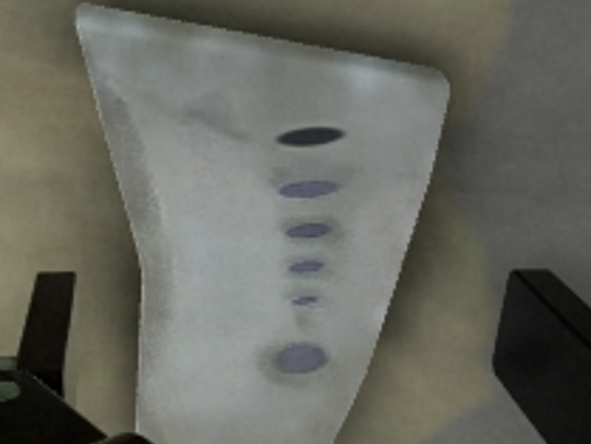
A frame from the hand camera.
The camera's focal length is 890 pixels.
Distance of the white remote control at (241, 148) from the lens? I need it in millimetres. 176
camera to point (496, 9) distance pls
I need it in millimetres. 178
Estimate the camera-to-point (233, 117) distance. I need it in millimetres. 172
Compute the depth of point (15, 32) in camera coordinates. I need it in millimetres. 167
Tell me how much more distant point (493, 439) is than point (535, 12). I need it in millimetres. 48
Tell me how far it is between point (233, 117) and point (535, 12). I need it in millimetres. 59
